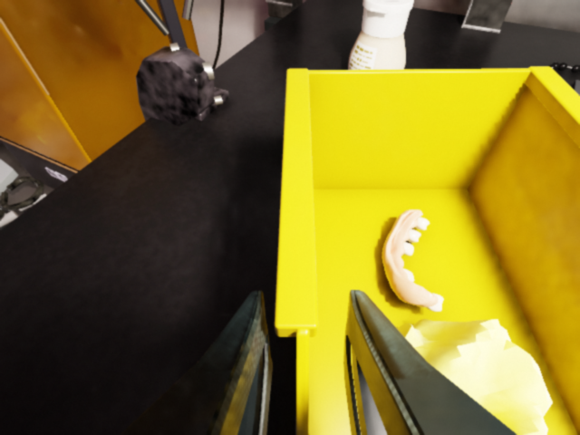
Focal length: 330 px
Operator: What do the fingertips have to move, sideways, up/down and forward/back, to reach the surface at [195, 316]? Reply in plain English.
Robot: 0.050 m to the left, 0.050 m down and 0.042 m forward from the fingertips.
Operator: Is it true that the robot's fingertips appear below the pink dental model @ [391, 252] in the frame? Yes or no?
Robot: Yes.
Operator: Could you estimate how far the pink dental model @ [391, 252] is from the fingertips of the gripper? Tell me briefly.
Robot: My estimate: 0.085 m.
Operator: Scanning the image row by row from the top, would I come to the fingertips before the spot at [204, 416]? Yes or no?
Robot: Yes.
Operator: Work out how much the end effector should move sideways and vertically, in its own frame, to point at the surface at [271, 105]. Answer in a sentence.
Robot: To line the gripper up with the surface at [271, 105] in its own frame, it should move 0.021 m to the left and 0.012 m up.
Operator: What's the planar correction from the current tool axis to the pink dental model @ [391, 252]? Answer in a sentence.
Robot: The sideways and vertical offset from the gripper's axis to the pink dental model @ [391, 252] is 0.047 m to the right and 0.028 m down.
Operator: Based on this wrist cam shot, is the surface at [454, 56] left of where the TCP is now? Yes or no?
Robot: no
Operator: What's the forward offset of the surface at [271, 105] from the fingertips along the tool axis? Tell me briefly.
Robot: 0.212 m ahead.
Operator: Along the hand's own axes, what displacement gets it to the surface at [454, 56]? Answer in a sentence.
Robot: The hand-frame displacement from the fingertips to the surface at [454, 56] is 0.156 m to the right, 0.043 m up and 0.289 m forward.
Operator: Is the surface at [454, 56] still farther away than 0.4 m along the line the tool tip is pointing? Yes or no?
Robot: no
